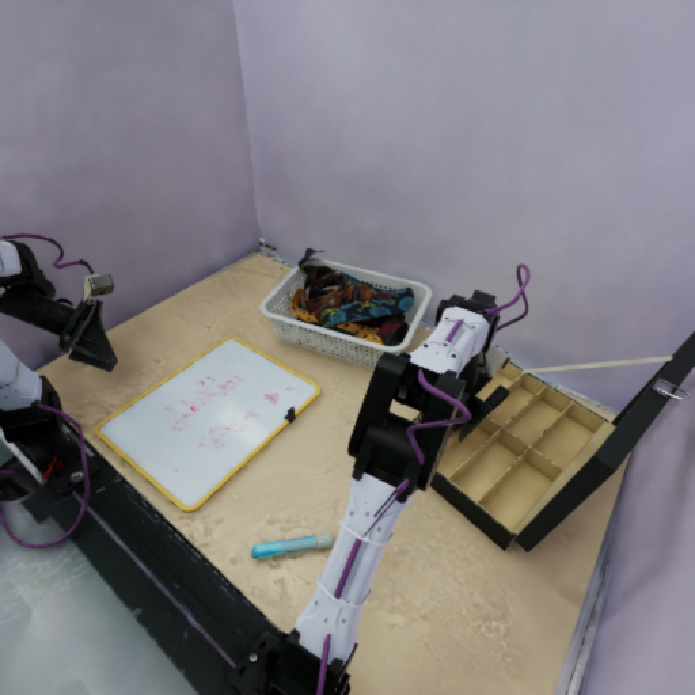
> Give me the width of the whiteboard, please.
36 cm.
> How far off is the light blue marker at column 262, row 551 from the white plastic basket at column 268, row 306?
53 cm.
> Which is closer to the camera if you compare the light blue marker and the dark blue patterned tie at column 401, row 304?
The light blue marker.
